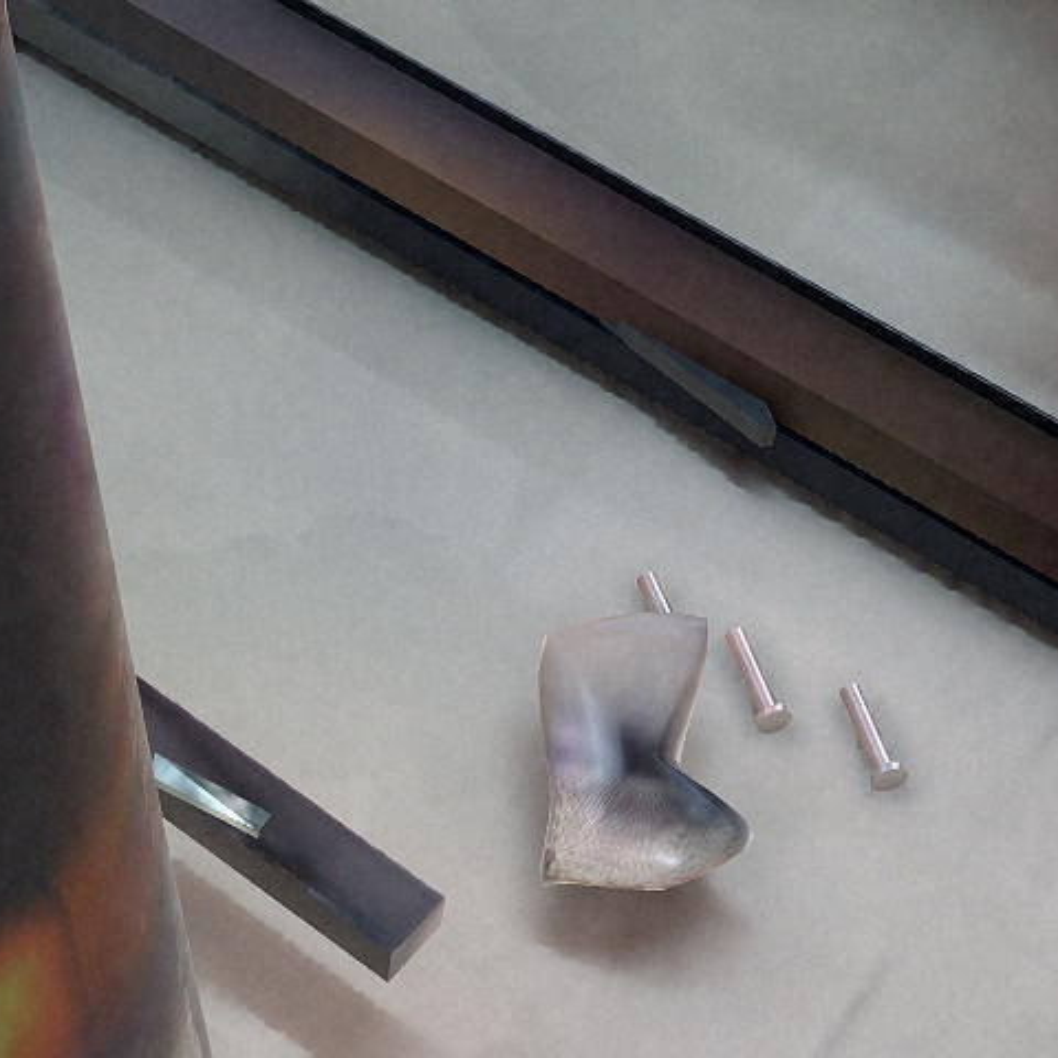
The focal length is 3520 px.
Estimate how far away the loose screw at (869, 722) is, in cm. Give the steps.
Physical size ≈ 3.1 cm
Opposite edges: (856, 683), (892, 789)
Size in the image = √((892 - 856)² + (789 - 683)²) = 112 px
Depth = focal length × physical size / size in the image = 3520 × 3.1 / 112 = 97.4 cm
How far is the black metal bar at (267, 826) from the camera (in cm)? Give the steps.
Physical size ≈ 2.3 cm
Opposite edges: (235, 870), (295, 789)
Size in the image = √((295 - 235)² + (870 - 789)²) = 101 px
Depth = focal length × physical size / size in the image = 3520 × 2.3 / 101 = 80.2 cm
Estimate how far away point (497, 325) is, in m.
0.99
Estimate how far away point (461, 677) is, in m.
0.92
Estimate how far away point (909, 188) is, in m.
1.03
